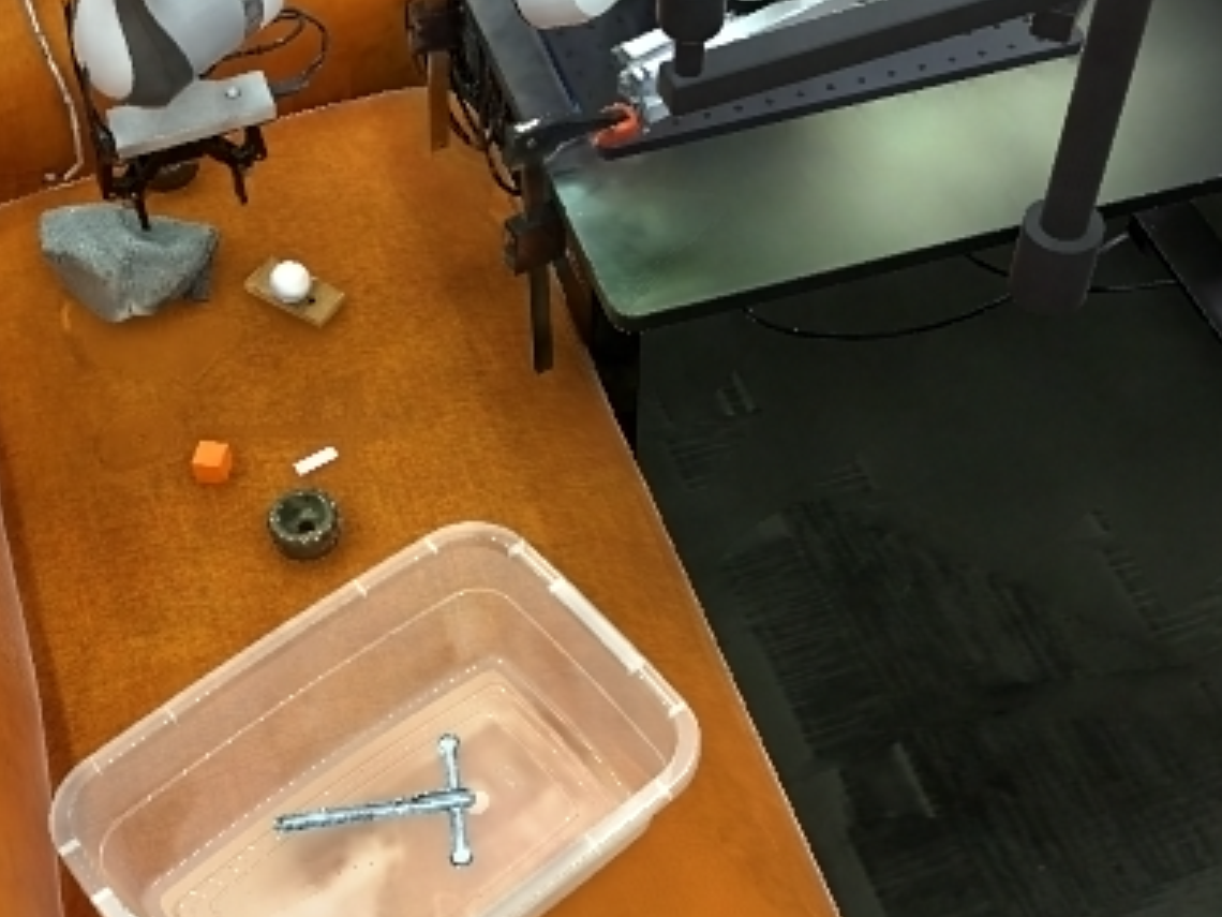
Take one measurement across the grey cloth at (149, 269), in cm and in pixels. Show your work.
Physical size ≈ 15.2 cm
Edges: (42, 248), (208, 282)
Size in pixels = √((208 - 42)² + (282 - 248)²) = 169 px
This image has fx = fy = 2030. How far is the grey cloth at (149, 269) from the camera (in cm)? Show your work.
Distance from the camera = focal length × physical size / size in pixels = 2030 × 15.2 / 169 = 182.6 cm
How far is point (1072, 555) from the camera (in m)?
2.221
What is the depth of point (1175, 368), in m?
2.382
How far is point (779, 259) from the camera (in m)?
1.473
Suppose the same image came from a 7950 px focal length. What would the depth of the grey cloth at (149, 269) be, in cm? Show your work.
Distance from the camera = focal length × physical size / size in pixels = 7950 × 15.2 / 169 = 715.0 cm
